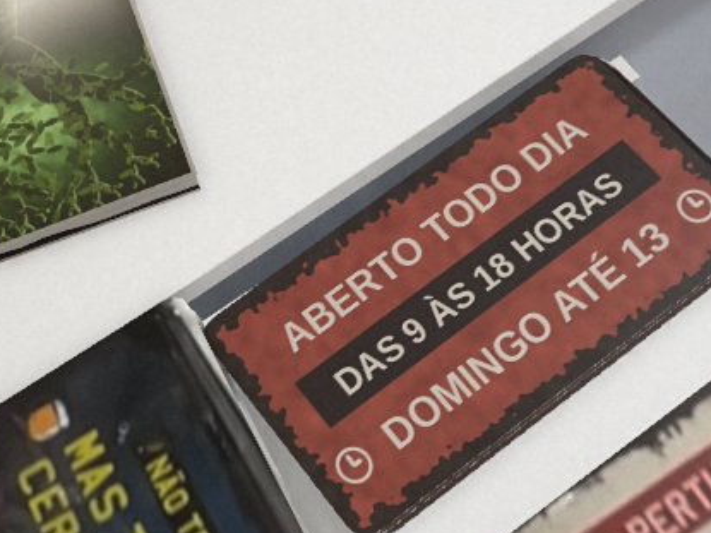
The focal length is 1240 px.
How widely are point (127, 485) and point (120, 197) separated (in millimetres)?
182

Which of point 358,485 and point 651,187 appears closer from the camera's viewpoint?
point 358,485

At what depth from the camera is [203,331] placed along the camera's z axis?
2.459 feet

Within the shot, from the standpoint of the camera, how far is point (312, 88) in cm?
80.3

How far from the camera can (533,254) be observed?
0.75 meters

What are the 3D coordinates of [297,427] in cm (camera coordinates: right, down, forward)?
(-3.4, 9.4, 71.8)

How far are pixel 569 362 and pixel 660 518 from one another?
0.10m

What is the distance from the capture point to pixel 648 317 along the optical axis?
2.397 feet

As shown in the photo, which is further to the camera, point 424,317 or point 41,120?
point 41,120

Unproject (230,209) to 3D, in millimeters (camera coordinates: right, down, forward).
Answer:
(-78, -35, 776)

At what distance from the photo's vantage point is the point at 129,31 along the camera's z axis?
0.81 metres

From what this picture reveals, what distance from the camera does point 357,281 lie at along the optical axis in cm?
74.9

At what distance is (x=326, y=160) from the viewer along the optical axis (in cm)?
78.4

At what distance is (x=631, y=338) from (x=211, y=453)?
252mm

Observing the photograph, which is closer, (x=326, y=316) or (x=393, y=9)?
(x=326, y=316)

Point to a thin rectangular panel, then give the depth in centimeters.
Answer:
(161, 201), 77.7 centimeters

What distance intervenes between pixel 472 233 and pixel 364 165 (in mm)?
82

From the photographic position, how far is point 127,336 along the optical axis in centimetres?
74.1
